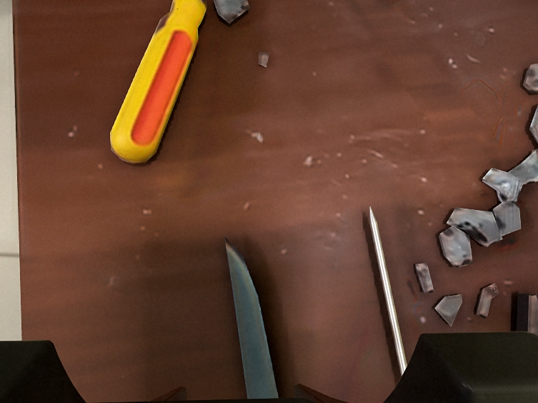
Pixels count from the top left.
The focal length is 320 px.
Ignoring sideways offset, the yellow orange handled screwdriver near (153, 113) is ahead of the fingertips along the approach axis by 9.9 centimetres.
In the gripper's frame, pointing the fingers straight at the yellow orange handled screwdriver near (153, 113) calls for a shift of 5.3 centimetres to the left and 11.5 centimetres up.
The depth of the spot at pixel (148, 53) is 20.6 centimetres.
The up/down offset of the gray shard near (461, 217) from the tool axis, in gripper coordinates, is 5.0 centimetres up.
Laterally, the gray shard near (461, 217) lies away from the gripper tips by 14.6 centimetres to the right.
